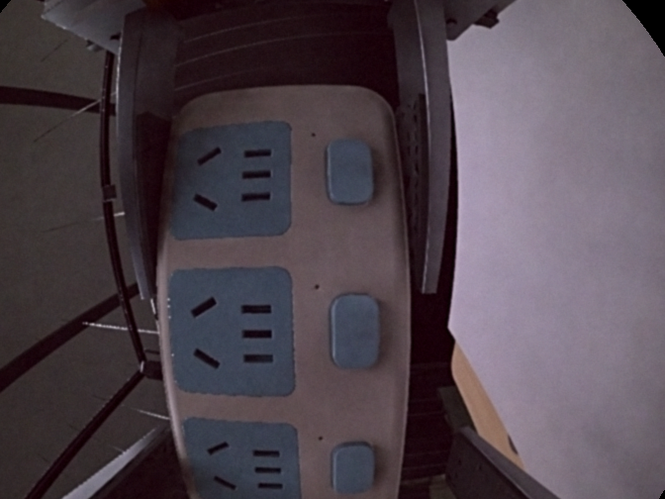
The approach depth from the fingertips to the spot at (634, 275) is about 0.9 cm.
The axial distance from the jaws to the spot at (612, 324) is 2.9 cm.
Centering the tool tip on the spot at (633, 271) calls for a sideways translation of 18.8 cm right.
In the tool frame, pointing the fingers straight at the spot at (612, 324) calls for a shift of 19.1 cm right and 3.3 cm up.
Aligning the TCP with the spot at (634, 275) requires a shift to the right.
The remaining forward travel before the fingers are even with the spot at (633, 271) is 1.0 cm.
